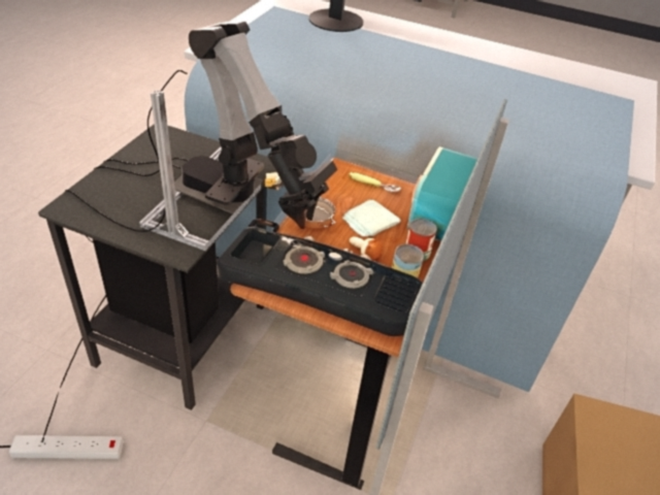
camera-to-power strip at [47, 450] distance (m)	1.70
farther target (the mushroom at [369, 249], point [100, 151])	point [100, 151]
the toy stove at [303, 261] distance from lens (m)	1.35
